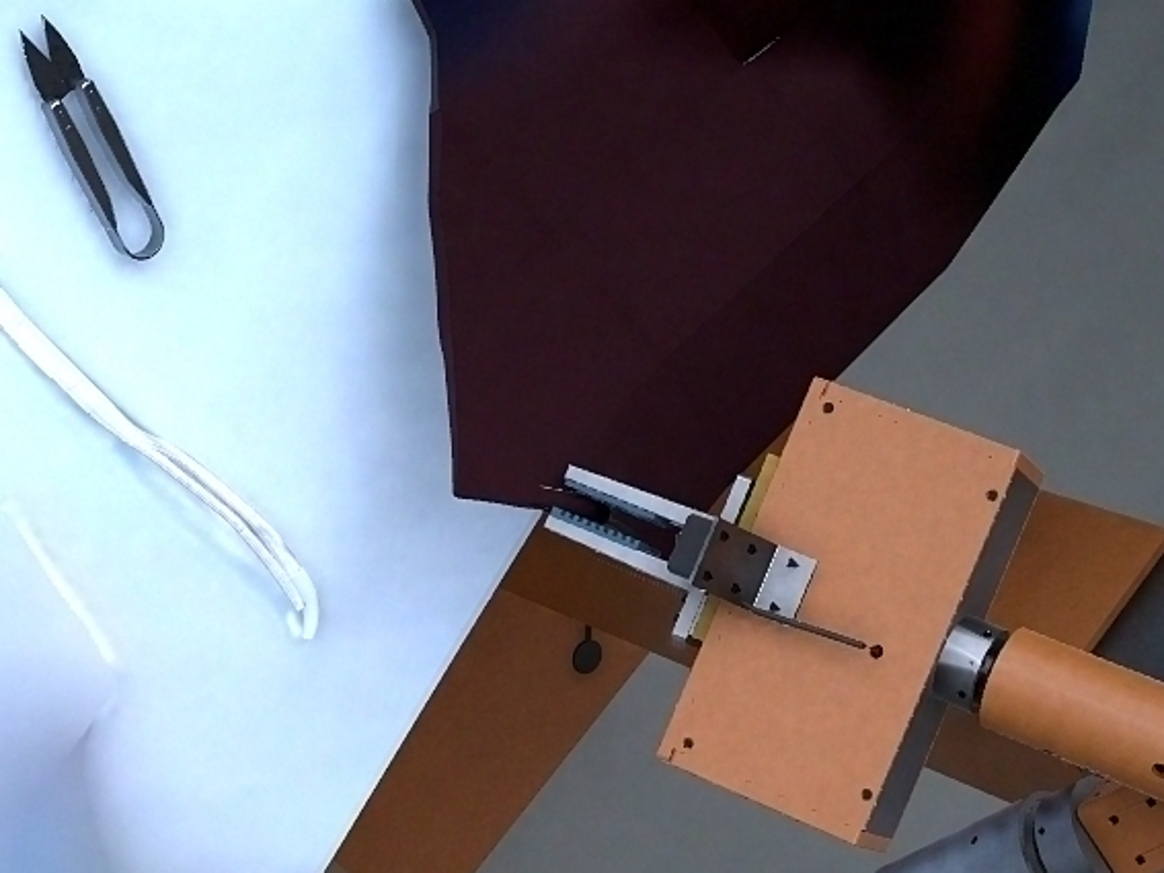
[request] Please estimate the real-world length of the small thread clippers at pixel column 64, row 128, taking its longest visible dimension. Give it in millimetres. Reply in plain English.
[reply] I'd say 92 mm.
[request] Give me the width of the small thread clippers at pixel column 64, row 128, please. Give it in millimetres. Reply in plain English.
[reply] Probably around 25 mm.
